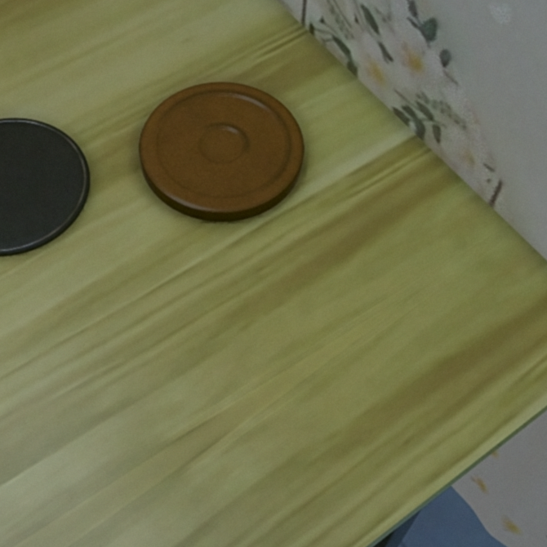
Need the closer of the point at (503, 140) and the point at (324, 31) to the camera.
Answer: The point at (503, 140)
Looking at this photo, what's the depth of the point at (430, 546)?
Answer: Around 1273 millimeters
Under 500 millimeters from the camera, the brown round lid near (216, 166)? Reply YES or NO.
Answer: NO
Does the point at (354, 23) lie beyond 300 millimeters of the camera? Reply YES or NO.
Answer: YES
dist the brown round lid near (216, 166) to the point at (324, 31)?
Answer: Around 143 millimeters
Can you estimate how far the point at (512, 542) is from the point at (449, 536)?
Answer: Around 372 millimeters
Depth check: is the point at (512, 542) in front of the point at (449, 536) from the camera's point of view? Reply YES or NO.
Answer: YES
